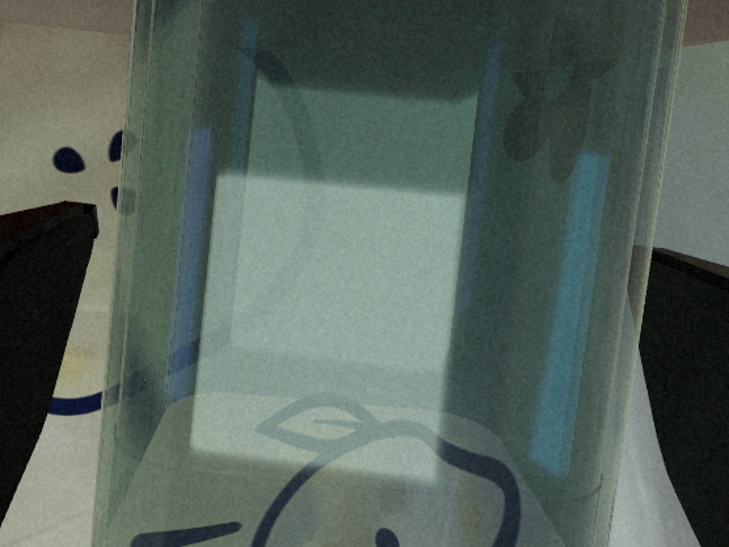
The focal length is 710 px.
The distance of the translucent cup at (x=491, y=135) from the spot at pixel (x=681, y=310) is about 4 cm.
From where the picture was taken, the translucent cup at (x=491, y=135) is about 8 cm away.
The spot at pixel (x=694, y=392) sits 9 cm from the camera.
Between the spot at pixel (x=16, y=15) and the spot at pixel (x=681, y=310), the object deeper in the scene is the spot at pixel (x=16, y=15).
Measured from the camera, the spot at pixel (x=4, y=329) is 7 cm away.
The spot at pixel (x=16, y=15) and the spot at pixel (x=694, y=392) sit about 35 cm from each other.
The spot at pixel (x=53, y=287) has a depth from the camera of 9 cm.
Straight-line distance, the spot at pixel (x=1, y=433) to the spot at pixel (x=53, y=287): 2 cm.
